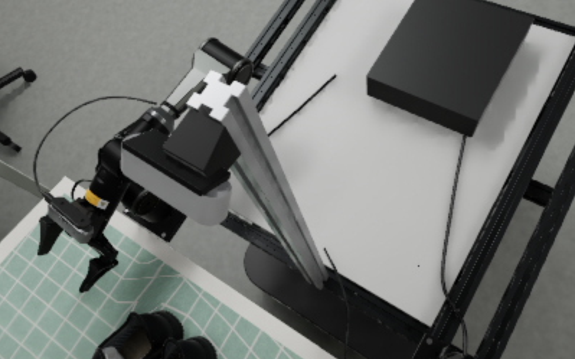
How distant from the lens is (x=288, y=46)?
107.5cm

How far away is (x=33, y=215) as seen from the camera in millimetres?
983

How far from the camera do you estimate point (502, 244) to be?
154.0cm

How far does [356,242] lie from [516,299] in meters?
0.276

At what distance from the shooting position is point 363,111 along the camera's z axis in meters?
1.006

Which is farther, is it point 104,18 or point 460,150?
point 104,18

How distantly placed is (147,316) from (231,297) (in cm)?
14.8

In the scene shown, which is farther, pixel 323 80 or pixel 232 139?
pixel 323 80

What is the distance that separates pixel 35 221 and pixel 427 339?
79.9 centimetres

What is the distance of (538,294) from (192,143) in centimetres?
147.1

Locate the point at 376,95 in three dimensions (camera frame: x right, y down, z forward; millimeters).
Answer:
(187, -177, 1000)

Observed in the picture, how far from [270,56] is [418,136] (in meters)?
1.134

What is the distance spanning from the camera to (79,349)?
860 millimetres

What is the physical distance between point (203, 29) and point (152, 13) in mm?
299

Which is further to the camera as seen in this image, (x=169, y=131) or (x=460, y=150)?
(x=460, y=150)

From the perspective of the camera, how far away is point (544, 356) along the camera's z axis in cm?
140.9

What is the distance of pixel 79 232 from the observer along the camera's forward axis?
0.693m

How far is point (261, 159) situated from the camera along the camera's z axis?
39.1 centimetres

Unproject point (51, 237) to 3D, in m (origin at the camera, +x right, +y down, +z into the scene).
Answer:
(-0.418, 0.101, 0.818)

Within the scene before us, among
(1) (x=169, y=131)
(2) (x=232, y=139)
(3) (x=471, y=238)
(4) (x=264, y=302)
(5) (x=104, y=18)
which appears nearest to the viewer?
(2) (x=232, y=139)

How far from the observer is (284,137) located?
3.326ft

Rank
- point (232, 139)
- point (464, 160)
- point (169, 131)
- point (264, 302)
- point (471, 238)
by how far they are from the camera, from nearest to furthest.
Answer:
point (232, 139) → point (169, 131) → point (471, 238) → point (464, 160) → point (264, 302)

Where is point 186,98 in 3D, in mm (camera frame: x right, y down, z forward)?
(-173, -139, 797)
